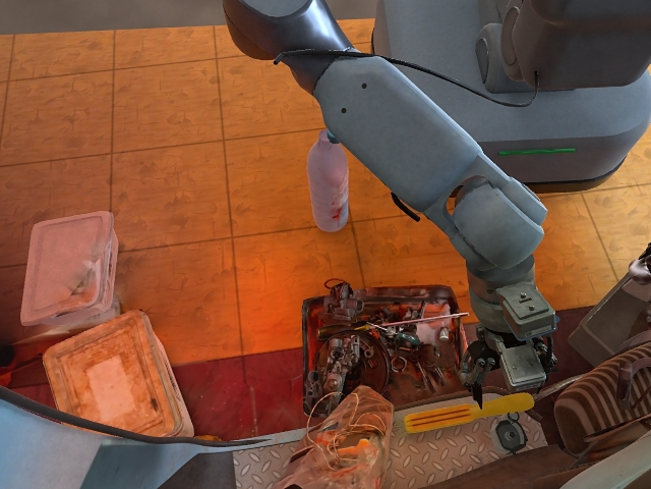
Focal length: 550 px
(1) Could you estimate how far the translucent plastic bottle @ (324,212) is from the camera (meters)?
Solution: 1.198
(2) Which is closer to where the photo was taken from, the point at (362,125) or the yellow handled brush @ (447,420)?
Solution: point at (362,125)
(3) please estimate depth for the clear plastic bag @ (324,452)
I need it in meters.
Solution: 0.791
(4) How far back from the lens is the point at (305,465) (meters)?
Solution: 0.789
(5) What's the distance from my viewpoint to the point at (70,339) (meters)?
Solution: 1.006
